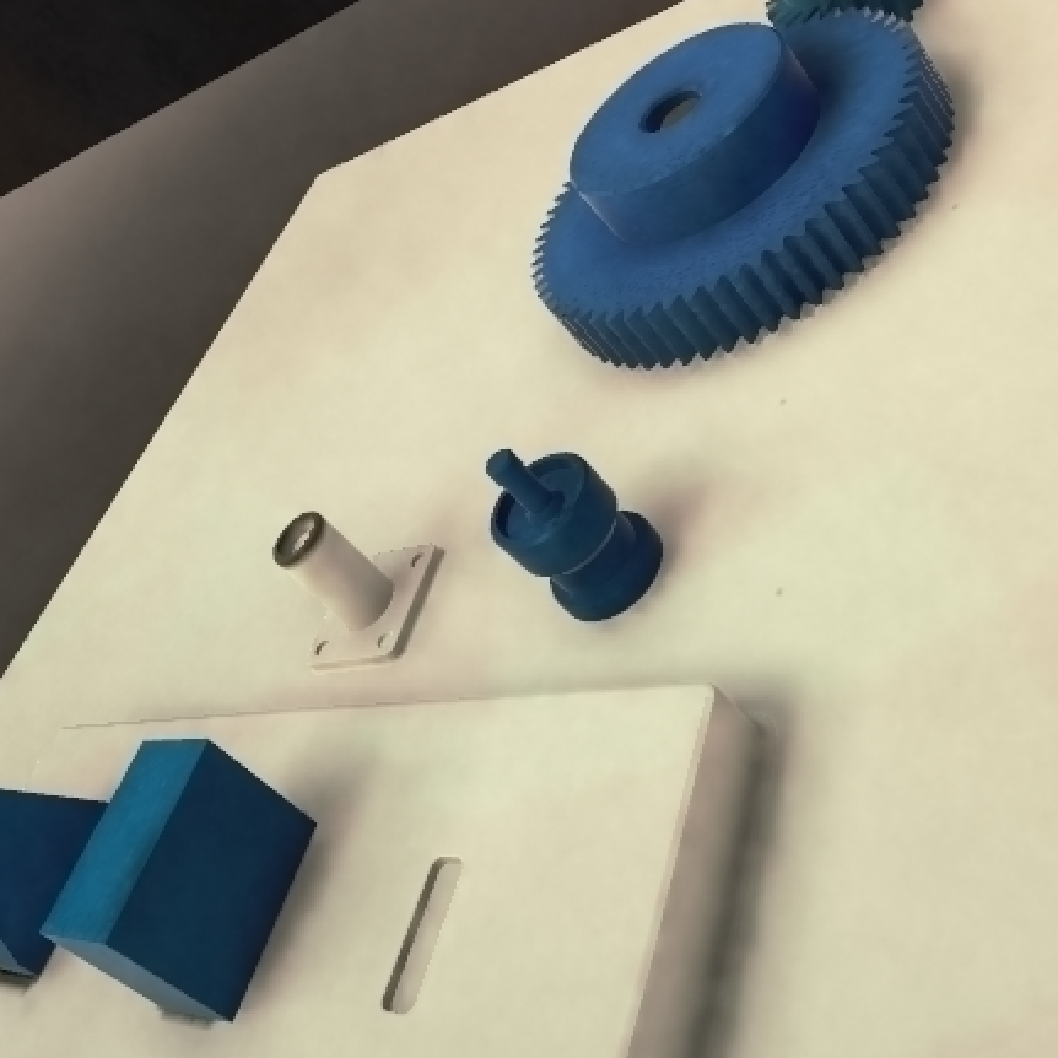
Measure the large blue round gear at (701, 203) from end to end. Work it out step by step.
Physical size ≈ 6.0 cm
Endpoints: (542, 303), (930, 60)
Size in the image = √((930 - 542)² + (303 - 60)²) = 458 px
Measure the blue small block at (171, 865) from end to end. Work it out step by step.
Physical size ≈ 2.1 cm
Endpoints: (96, 825), (274, 921)
Size in the image = √((274 - 96)² + (921 - 825)²) = 202 px
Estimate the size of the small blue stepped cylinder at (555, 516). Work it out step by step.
Physical size ≈ 2.3 cm
Endpoints: (491, 454), (640, 598)
Size in the image = √((640 - 491)² + (598 - 454)²) = 207 px
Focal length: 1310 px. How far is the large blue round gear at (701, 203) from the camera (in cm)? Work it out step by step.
Depth = focal length × physical size / size in the image = 1310 × 6.0 / 458 = 17.2 cm
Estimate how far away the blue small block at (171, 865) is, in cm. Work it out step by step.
Depth = focal length × physical size / size in the image = 1310 × 2.1 / 202 = 13.6 cm
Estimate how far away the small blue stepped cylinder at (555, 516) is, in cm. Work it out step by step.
Depth = focal length × physical size / size in the image = 1310 × 2.3 / 207 = 14.6 cm
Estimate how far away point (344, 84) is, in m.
0.395
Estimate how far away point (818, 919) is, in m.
0.106
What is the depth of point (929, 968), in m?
0.098
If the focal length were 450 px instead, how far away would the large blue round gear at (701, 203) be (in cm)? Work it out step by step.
Depth = focal length × physical size / size in the image = 450 × 6.0 / 458 = 5.9 cm
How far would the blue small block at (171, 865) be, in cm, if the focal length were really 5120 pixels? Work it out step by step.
Depth = focal length × physical size / size in the image = 5120 × 2.1 / 202 = 53.2 cm
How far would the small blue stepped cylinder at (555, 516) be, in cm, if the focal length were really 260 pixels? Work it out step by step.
Depth = focal length × physical size / size in the image = 260 × 2.3 / 207 = 2.9 cm
